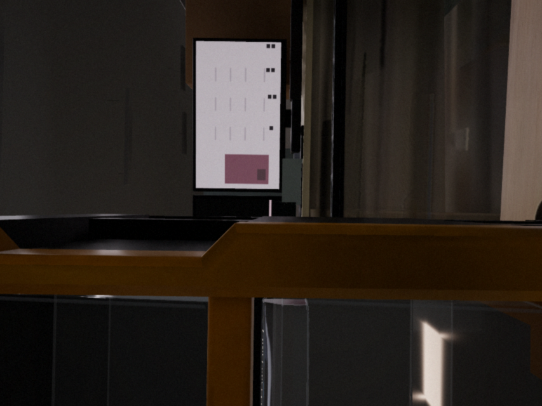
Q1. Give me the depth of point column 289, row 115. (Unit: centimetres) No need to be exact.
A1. 160 cm.

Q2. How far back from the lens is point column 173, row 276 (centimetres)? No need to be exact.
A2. 10 cm.

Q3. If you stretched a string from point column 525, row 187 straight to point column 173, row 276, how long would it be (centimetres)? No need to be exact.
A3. 37 cm.

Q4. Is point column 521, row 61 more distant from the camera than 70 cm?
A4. No.

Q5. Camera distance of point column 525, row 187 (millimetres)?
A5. 364 mm.

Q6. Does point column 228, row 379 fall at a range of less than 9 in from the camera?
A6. Yes.

